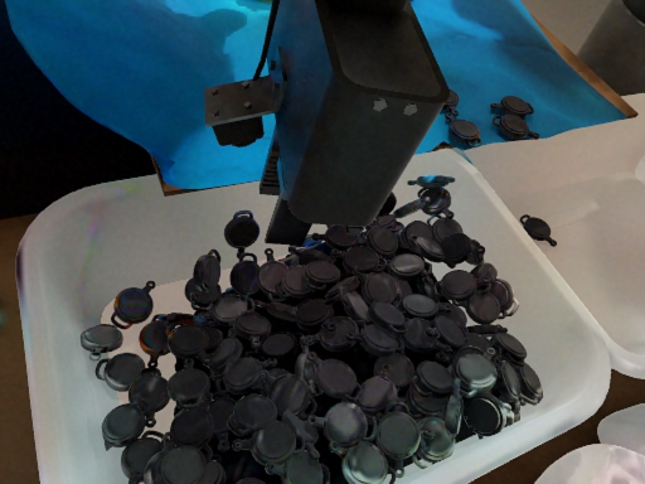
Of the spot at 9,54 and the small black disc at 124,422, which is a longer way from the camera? spot at 9,54
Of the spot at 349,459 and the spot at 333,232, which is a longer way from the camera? spot at 333,232
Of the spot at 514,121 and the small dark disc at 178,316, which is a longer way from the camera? spot at 514,121
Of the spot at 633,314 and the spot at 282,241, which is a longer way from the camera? spot at 633,314
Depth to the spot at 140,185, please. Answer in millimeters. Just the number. 361
